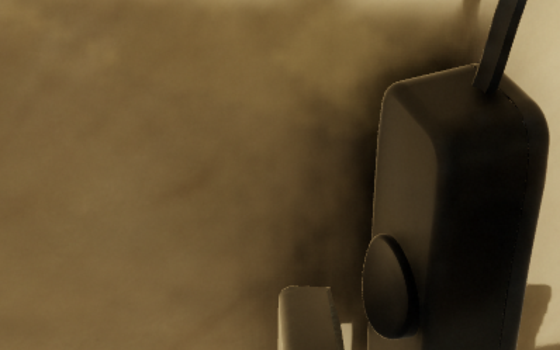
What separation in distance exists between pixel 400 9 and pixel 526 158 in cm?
2.5

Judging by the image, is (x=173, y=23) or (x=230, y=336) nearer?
(x=173, y=23)

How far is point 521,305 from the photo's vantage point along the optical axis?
0.512ft

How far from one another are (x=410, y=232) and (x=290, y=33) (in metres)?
0.03

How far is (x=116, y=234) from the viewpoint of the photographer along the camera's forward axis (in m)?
0.15

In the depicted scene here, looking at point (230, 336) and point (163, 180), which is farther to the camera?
point (230, 336)

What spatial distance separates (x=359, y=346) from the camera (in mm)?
180

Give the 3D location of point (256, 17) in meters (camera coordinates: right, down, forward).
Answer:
(-0.003, -0.019, 0.138)

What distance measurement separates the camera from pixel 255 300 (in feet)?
0.54

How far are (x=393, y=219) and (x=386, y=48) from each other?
2.4 centimetres

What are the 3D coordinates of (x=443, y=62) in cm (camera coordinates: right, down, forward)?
(2.2, -1.5, 15.3)

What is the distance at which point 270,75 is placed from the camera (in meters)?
0.14

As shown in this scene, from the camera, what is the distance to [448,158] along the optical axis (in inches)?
5.37

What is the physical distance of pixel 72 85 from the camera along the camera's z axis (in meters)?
0.13

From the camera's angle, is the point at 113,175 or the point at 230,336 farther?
the point at 230,336

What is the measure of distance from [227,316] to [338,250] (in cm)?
1.9

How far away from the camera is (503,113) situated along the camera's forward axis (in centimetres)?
13.9
